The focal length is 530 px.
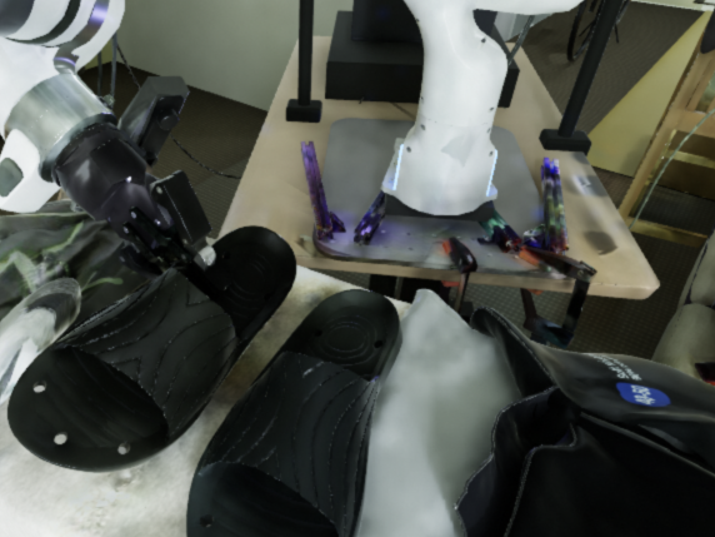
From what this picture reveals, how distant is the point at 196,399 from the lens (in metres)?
0.381

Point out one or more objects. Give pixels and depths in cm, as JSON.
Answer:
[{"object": "black slipper", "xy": [93, 387], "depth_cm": 36.4}]

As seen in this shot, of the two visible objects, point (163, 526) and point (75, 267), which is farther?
point (75, 267)

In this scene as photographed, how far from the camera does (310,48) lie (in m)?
1.157

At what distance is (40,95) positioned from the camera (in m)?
0.413

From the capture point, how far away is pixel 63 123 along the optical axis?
1.361 feet

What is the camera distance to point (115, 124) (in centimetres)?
47.6

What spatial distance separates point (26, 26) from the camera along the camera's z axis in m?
0.368

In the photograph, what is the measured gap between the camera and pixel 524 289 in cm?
91.3

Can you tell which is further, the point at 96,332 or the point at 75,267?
the point at 75,267

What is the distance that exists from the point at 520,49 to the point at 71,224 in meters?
1.513

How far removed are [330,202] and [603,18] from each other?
1.942ft

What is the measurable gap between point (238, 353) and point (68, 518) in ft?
0.563

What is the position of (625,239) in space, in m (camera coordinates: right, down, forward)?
(0.421, -0.040, 0.962)

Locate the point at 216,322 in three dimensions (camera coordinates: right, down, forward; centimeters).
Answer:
(-11.0, 4.2, 38.7)

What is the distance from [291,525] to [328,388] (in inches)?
3.53

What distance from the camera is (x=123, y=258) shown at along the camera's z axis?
1.614 feet
